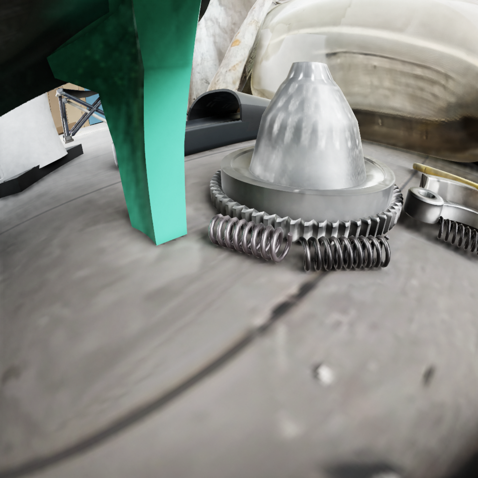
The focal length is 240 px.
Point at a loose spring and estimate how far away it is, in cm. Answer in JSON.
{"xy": [252, 242], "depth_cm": 8.4}
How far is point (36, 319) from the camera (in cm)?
6.3
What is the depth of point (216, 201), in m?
0.118
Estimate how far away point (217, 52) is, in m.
0.528
